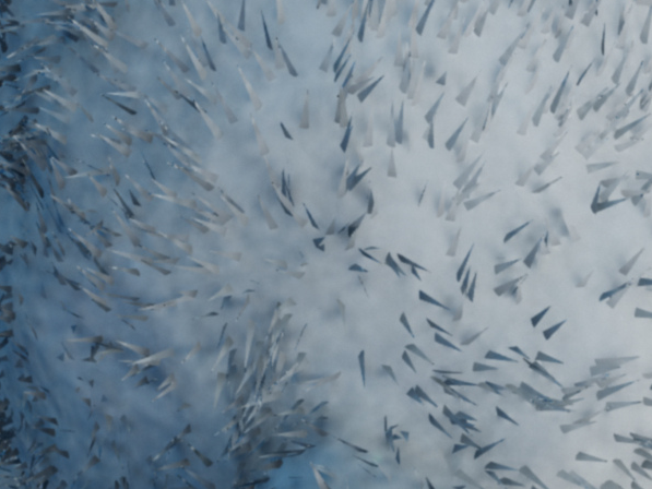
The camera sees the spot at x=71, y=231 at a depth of 4 inches.
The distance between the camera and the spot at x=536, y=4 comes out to 3 inches.
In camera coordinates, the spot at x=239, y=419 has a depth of 3 inches.
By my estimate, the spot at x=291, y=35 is 3 inches from the camera.
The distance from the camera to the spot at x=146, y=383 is 4 inches.
